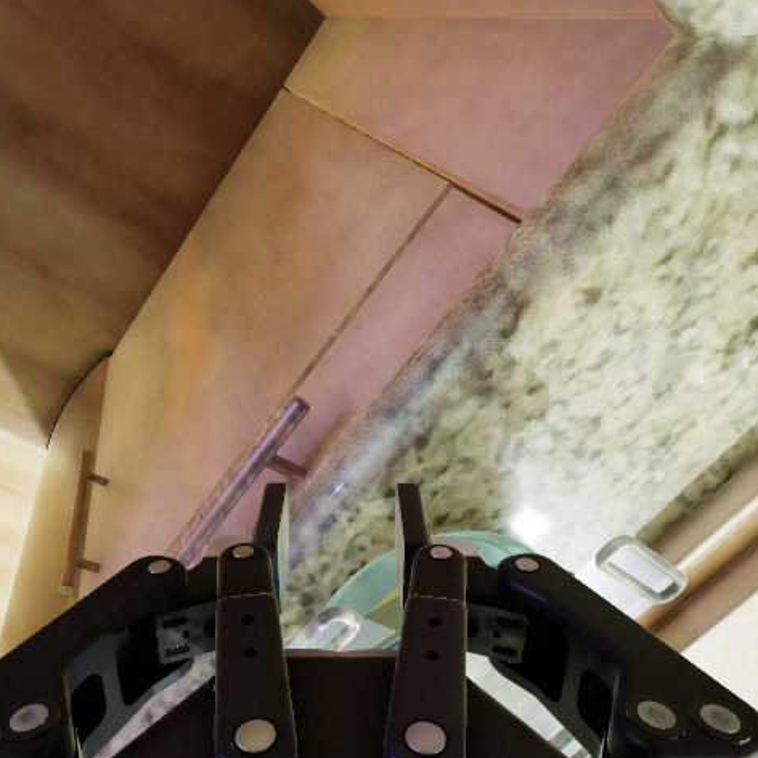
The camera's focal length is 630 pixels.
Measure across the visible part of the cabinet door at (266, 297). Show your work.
Actual size ≈ 46.2 cm
Opposite edges: (78, 593), (369, 137)
Apparent size = sqrt((369 - 78)^2 + (593 - 137)^2) = 541 px
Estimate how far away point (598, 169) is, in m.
0.212
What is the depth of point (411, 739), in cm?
9.1
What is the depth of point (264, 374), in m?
0.449
